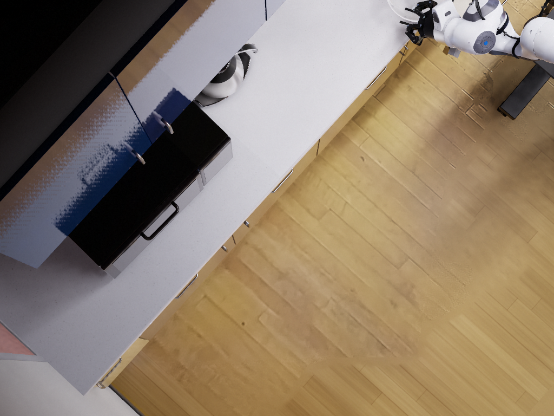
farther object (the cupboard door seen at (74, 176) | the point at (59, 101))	the cupboard door seen at (74, 176)
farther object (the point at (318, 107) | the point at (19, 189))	the point at (318, 107)
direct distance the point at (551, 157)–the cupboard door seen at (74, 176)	2.40 metres
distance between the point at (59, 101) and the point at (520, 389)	2.77 metres
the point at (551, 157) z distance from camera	5.13 metres
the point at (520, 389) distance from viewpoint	5.04 metres
